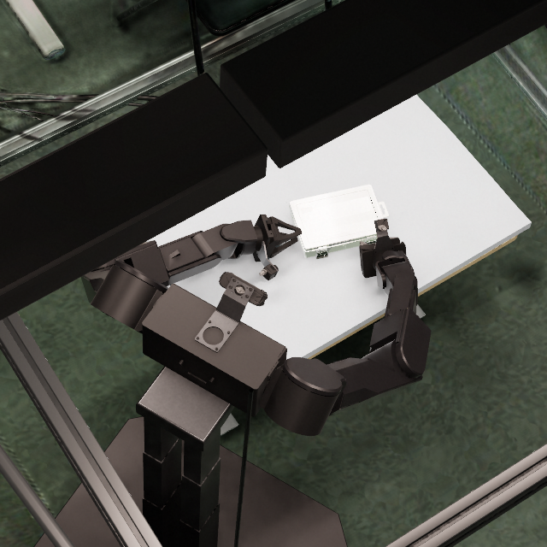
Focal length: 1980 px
Give me the range from the camera to the clear plastic compartment box at [326, 226].

448 centimetres

Quick sanity check: the surface at [86, 518] more than 900 centimetres out from the camera? Yes or no?

No

How far is the surface at [208, 454] from me, looking through this camera?

392 centimetres

Which is farther from the spot the photo was taken from, the surface at [213, 394] or the surface at [173, 545]?

The surface at [173, 545]

whats closer to the camera the surface at [177, 512] or the surface at [84, 83]

The surface at [177, 512]

So how far away from us is the surface at [494, 116] in this picture?

548 centimetres

